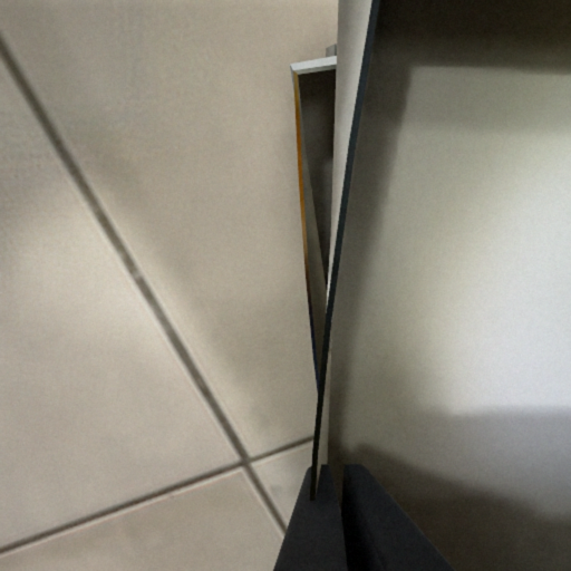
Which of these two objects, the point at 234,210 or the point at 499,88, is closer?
the point at 499,88

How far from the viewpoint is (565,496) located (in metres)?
0.108

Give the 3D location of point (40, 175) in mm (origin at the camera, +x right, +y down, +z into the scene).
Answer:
(-75, -33, 159)

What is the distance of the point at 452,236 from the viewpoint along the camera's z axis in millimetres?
87

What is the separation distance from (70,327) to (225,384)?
2.23 inches

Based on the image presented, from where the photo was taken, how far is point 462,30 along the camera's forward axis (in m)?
0.076

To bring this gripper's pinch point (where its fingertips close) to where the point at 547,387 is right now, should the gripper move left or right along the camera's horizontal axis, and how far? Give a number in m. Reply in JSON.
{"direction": "right", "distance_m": 0.041}

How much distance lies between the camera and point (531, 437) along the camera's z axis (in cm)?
10.2

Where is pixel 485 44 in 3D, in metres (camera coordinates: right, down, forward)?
(0.029, -0.035, 0.076)

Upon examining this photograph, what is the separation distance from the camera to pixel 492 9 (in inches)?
2.94

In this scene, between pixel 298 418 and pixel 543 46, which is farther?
pixel 298 418

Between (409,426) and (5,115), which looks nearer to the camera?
(409,426)

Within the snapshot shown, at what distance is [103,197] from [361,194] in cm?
10.4

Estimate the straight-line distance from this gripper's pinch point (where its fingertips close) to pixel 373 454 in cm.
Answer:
2.1

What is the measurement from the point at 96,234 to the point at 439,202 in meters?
0.118

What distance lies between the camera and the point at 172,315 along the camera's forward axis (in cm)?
17.6

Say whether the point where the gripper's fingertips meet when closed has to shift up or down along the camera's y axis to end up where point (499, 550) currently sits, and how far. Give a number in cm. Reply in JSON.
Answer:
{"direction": "down", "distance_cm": 2.4}

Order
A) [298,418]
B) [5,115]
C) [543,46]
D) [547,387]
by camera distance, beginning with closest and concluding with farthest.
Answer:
[543,46] < [547,387] < [5,115] < [298,418]

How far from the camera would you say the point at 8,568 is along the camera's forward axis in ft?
0.727

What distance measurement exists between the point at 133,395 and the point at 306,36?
13.2cm

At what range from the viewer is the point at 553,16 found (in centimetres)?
7.5

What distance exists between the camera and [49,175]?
15.9 cm

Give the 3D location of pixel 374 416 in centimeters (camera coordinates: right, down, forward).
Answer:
(1.7, 2.5, 10.1)

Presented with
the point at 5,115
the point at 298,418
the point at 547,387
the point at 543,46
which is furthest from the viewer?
the point at 298,418

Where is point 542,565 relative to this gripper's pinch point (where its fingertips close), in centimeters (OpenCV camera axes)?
(4.9, 2.8, 3.1)

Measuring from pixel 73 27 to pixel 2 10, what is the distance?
0.75 inches

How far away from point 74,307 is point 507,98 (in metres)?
0.147
